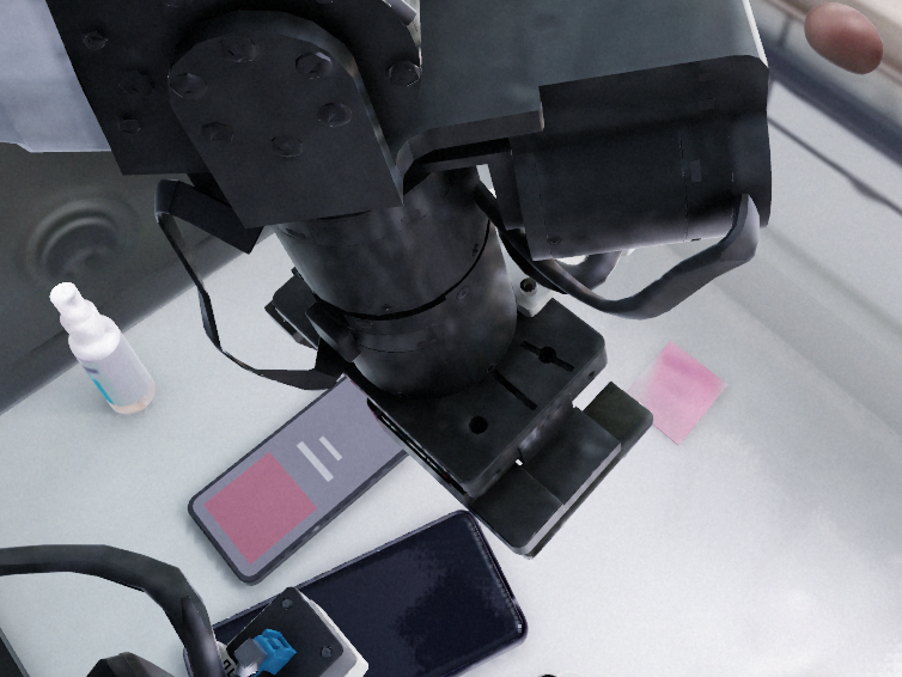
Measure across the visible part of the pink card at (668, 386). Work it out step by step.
Real span: about 4.3 cm
Opposite edges: (646, 368), (703, 415)
Span in pixels = sqrt((703 - 646)^2 + (415 - 368)^2) = 74 px
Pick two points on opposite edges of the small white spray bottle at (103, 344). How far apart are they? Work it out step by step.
Real span: about 2.8 cm
Opposite edges: (79, 362), (121, 332)
Span in pixels = sqrt((121 - 79)^2 + (362 - 332)^2) = 52 px
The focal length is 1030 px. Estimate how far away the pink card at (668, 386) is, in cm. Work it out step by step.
Depth = focal length * real span / span in pixels = 1030 * 4.3 / 74 = 59.9 cm
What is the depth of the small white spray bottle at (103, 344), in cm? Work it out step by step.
Depth = focal length * real span / span in pixels = 1030 * 2.8 / 52 = 55.5 cm
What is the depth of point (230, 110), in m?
0.19
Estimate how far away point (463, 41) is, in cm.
23.2
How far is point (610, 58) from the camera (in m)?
0.22
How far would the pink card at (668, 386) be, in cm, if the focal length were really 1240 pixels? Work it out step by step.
Depth = focal length * real span / span in pixels = 1240 * 4.3 / 74 = 72.1 cm
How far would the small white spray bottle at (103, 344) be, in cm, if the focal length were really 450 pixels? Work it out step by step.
Depth = focal length * real span / span in pixels = 450 * 2.8 / 52 = 24.2 cm
